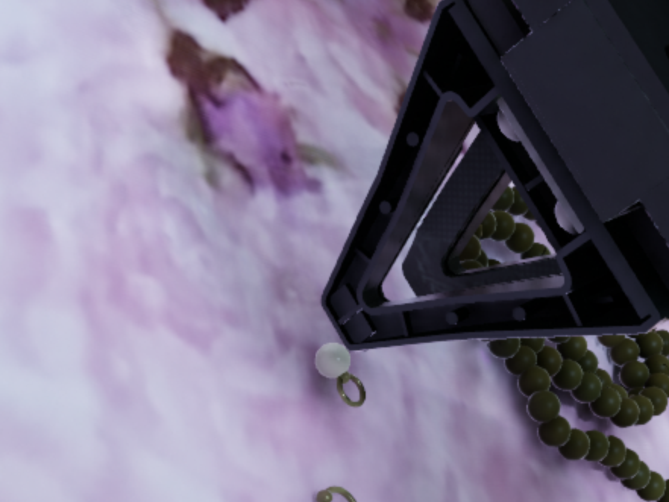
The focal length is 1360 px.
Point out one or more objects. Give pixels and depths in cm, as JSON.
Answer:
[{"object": "dark bead necklace", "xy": [533, 378], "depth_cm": 35.9}, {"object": "white pearl earring", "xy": [328, 358], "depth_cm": 30.8}, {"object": "small gold ring", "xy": [323, 499], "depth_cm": 29.1}]

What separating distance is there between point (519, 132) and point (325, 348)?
0.095m

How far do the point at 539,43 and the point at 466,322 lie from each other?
0.075m

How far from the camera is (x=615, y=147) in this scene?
207 millimetres

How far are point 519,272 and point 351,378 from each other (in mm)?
47

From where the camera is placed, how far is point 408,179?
0.259 m

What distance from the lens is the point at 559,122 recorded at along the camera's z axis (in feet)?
0.693

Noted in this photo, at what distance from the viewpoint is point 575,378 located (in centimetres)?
36.8

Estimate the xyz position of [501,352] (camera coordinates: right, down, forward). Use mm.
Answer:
(44, 27, 359)

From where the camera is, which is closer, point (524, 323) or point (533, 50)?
point (533, 50)

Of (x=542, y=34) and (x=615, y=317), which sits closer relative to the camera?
(x=542, y=34)

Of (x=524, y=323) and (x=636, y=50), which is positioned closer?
(x=636, y=50)

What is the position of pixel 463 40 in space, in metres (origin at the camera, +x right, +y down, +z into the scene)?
(0.024, -0.039, 0.250)

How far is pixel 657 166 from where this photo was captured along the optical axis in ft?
0.667

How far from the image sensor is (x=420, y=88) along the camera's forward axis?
0.822 ft

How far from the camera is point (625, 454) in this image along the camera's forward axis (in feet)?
1.206

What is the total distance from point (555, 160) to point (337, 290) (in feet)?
0.236

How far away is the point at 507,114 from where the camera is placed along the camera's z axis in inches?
9.16
